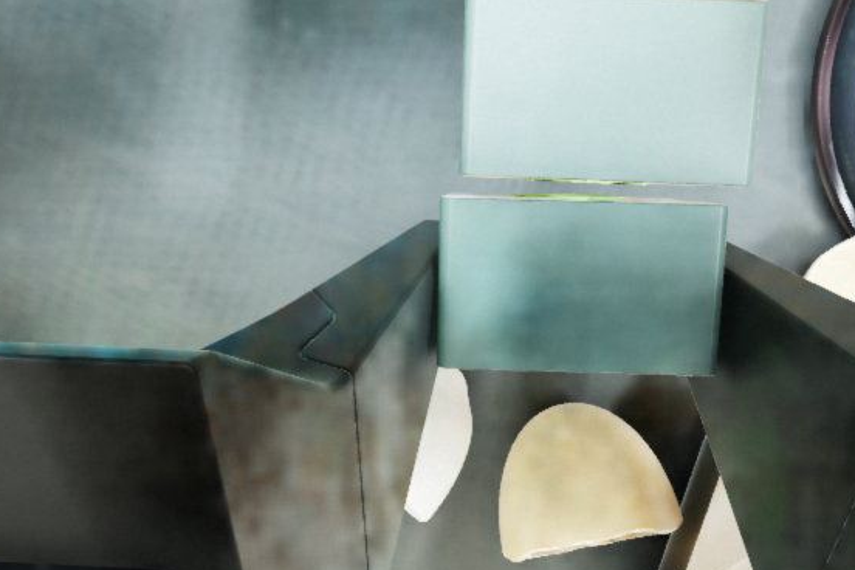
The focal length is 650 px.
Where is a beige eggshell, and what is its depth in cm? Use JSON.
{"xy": [575, 446], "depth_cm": 14.6}
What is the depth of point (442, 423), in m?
0.147
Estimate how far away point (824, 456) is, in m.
0.064
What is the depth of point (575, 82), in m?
0.078
